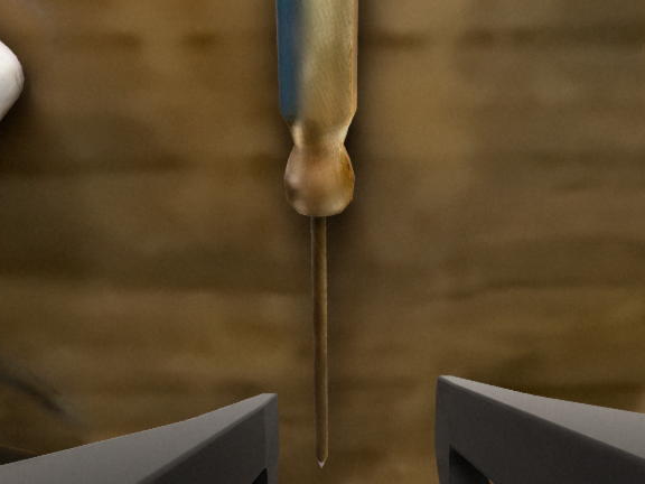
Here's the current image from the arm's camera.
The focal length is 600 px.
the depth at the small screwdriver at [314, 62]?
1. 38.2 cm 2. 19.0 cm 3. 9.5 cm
3. 9.5 cm
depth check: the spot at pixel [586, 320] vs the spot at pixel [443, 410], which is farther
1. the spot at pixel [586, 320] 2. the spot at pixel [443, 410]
1. the spot at pixel [586, 320]
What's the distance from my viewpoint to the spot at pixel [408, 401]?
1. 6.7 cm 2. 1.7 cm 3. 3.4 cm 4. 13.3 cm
4. 13.3 cm
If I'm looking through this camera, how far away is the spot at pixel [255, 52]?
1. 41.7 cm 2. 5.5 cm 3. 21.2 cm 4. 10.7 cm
4. 10.7 cm
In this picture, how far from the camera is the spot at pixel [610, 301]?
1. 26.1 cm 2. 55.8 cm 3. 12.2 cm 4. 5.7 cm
3. 12.2 cm
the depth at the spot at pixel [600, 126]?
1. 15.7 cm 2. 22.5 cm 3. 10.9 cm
3. 10.9 cm
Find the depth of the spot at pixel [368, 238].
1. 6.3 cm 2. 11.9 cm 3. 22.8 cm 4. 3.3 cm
2. 11.9 cm
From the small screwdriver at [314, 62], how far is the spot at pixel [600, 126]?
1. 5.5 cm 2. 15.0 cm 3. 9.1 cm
1. 5.5 cm
